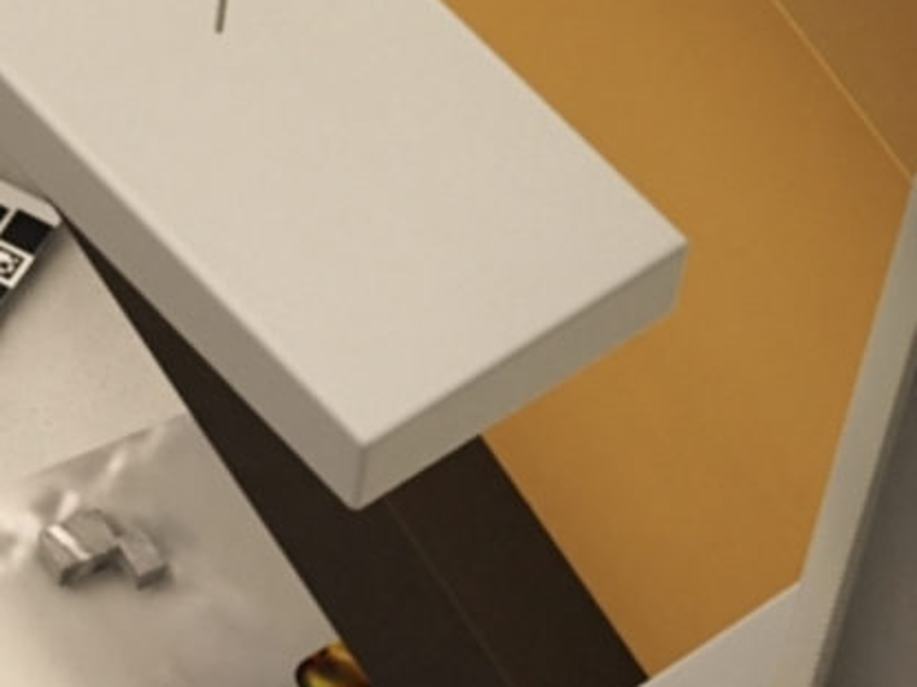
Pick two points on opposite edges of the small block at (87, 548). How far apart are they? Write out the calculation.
Actual size ≈ 8.1 cm
Edges: (37, 547), (158, 550)
Apparent size = sqrt((158 - 37)^2 + (550 - 547)^2) = 121 px
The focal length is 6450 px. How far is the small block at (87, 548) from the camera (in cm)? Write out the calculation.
Depth = focal length * actual size / apparent size = 6450 * 8.1 / 121 = 431.8 cm
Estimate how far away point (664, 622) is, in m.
3.421
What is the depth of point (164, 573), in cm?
434.9
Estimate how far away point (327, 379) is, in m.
2.586
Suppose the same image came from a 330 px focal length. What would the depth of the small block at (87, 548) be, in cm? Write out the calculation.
Depth = focal length * actual size / apparent size = 330 * 8.1 / 121 = 22.1 cm
